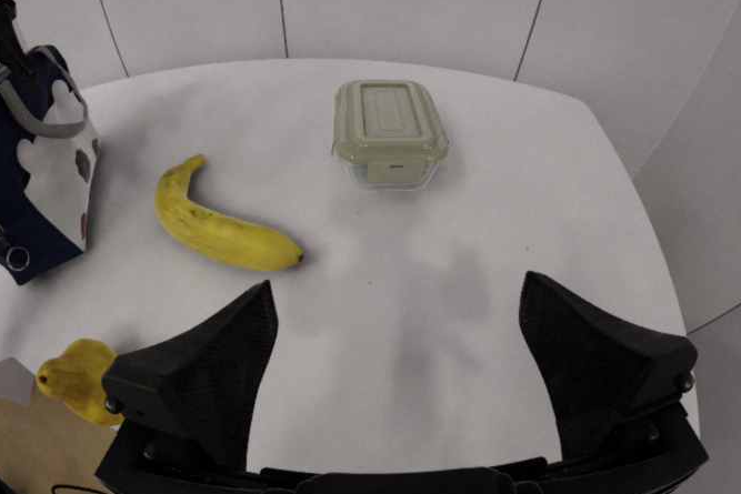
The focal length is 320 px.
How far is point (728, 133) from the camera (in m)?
0.294
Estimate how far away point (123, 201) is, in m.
0.285
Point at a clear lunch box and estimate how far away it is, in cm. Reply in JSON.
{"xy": [358, 175], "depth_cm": 27.8}
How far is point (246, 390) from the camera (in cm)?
8.9
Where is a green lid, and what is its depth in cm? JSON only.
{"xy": [387, 137], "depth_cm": 26.2}
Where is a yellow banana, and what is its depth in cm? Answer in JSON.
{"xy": [209, 238], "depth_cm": 22.8}
